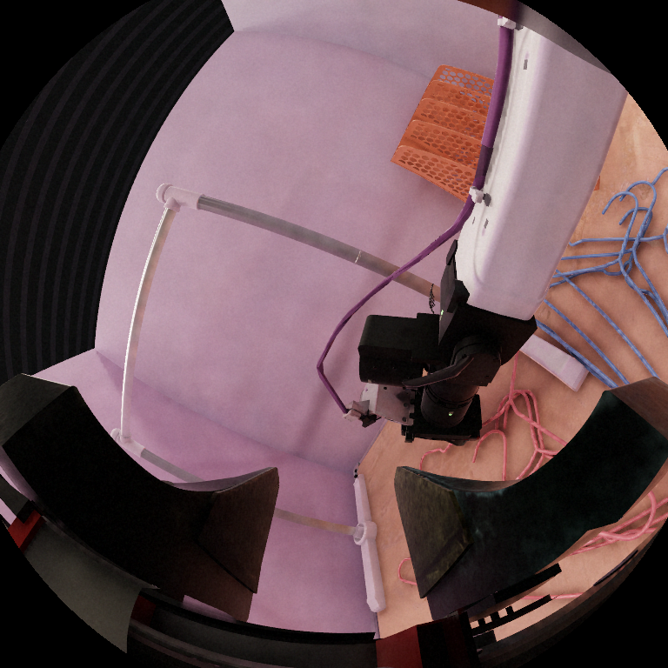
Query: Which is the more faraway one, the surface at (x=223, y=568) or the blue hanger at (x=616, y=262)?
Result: Looks like the blue hanger at (x=616, y=262).
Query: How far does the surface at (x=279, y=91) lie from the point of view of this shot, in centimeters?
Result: The camera is 48.9cm from the surface at (x=279, y=91).
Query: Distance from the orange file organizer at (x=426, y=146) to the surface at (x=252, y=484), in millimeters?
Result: I'd say 663mm.
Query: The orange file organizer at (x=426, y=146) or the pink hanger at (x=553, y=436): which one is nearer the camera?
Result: Going with the pink hanger.
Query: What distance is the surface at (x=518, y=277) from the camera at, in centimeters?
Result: About 11.4cm from the camera.
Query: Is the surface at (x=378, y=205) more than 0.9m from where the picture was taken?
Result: nope
